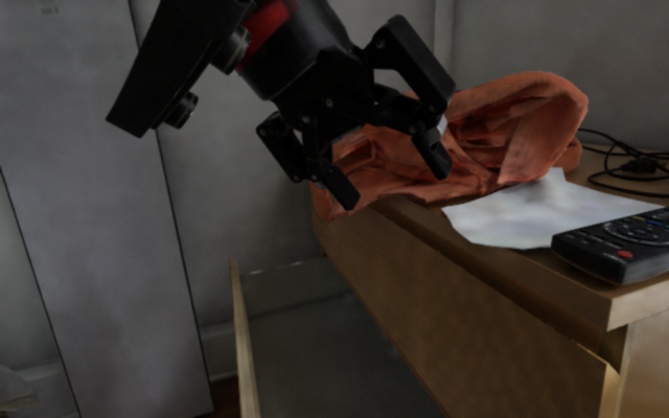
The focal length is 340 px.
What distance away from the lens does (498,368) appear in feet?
1.02

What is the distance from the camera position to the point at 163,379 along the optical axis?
97.5cm

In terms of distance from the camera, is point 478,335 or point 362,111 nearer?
point 362,111

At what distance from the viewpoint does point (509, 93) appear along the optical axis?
0.35 metres

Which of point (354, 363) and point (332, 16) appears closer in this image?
point (332, 16)

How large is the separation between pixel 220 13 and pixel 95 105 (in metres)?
0.88

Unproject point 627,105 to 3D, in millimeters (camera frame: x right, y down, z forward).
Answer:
(531, -188, 610)

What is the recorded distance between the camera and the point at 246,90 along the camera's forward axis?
3.042 feet

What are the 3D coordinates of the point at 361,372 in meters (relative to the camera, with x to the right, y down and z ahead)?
(0.058, 0.357, 0.736)

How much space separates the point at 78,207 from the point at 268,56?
0.87 metres

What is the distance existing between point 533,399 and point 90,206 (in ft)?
3.17

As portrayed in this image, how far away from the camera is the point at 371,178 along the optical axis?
0.48 meters

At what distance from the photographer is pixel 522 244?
10.08 inches

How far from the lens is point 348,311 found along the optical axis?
0.94 metres

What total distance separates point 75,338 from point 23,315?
0.680 ft

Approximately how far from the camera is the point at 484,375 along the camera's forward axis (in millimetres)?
332

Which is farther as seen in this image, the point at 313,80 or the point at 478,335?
the point at 478,335
